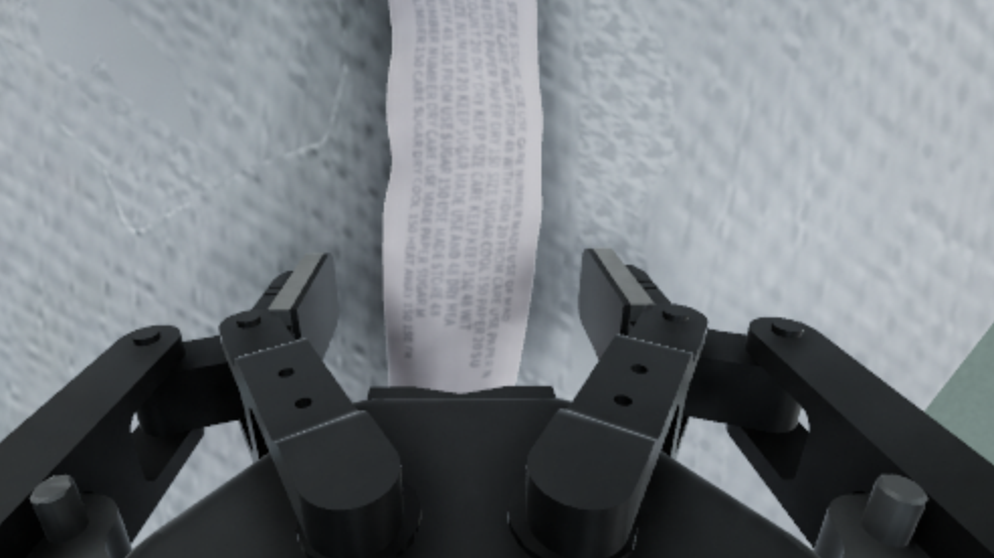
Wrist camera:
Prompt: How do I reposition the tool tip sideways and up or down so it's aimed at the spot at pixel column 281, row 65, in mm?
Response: 53 to the left, 56 up

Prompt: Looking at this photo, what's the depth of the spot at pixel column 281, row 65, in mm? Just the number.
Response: 163

